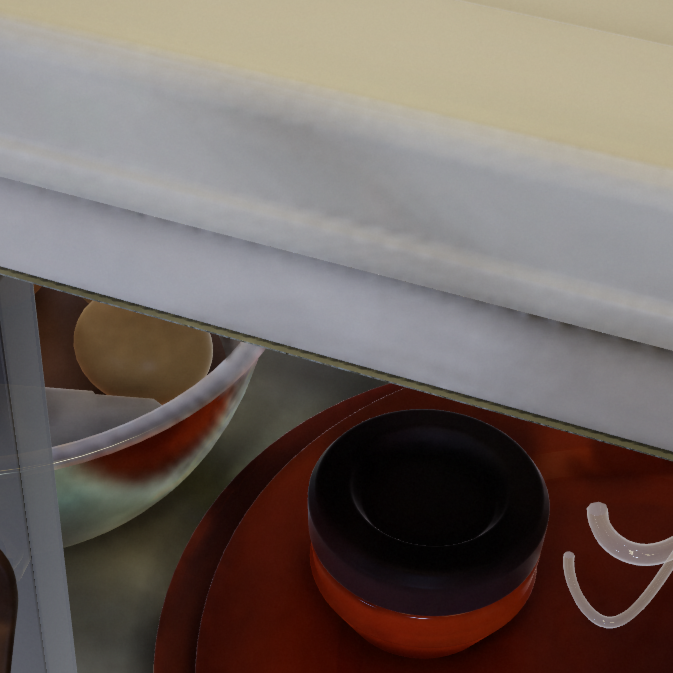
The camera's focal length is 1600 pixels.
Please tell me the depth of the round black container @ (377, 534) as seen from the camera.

About 16.6 inches from the camera.

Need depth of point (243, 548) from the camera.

I'd estimate 18.2 inches.

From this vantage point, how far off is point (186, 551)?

About 18.4 inches from the camera.

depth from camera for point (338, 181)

Point (338, 181) sits about 6.8 inches away.

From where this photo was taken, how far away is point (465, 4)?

It's roughly 7.2 inches from the lens.

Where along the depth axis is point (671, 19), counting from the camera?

Roughly 8.0 inches.

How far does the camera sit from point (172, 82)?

Roughly 6.8 inches from the viewpoint.

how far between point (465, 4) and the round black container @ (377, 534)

About 10.1 inches.

